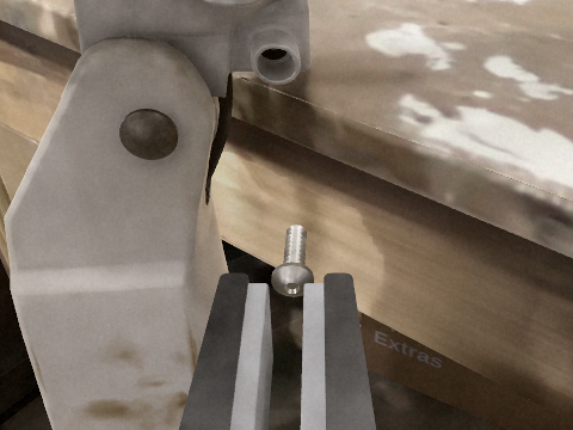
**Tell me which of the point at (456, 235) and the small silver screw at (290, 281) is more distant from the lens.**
the point at (456, 235)

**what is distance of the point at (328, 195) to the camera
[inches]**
10.4 inches

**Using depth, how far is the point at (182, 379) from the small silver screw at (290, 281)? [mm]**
132 millimetres

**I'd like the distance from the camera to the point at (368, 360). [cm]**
108.3 centimetres

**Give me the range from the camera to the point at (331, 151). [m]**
0.204 metres

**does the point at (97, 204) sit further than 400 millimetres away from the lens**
no

